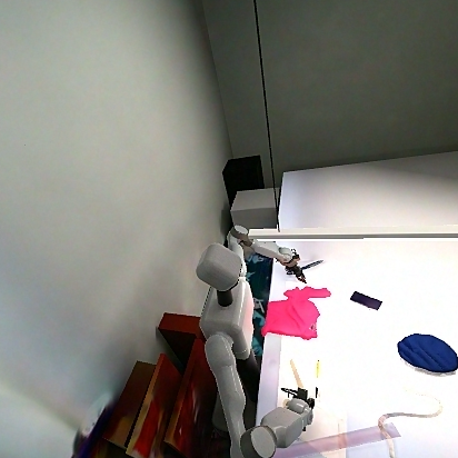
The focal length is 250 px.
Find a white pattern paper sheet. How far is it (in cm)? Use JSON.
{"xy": [330, 380], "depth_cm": 133.6}
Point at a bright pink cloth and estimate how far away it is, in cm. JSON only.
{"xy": [284, 320], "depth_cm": 166.3}
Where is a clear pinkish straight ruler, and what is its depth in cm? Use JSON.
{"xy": [302, 449], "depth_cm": 116.2}
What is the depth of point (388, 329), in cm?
144.5
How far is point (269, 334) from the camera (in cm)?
162.9
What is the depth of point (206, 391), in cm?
182.9
